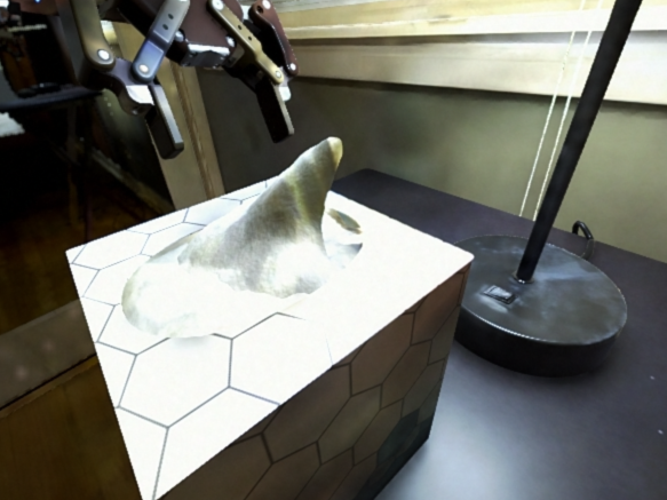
**Question:** Estimate the distance that separates the patterned tissue box at [259, 419] and the spot at pixel [579, 78]. (in cm) Answer in JSON.
**Answer:** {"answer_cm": 46.0}

**Question:** Between the spot at pixel [476, 278] and the patterned tissue box at [259, 419], what's closest to the camera? Answer in JSON.
**Answer:** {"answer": "patterned tissue box at [259, 419]"}

**Question:** Please tell me whether the spot at pixel [348, 429] or the table lamp at [548, 327] is farther from the camera. Answer in JSON.
**Answer:** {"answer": "table lamp at [548, 327]"}

**Question:** Which would the camera see as farther away: the spot at pixel [604, 343] or the spot at pixel [382, 323]? Answer in JSON.
**Answer:** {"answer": "spot at pixel [604, 343]"}

**Question:** Tell me how far it is between the table lamp at [548, 327] and the spot at pixel [348, 429]. (in cm) Answer in JSON.
**Answer:** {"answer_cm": 16.5}

**Question:** Given 10 centimetres, is the spot at pixel [579, 78] nearer the camera than that? Answer in JSON.
**Answer:** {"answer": false}

**Question:** Depth to the spot at pixel [620, 122], please. (in cm) Answer in JSON.
**Answer:** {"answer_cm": 37.5}

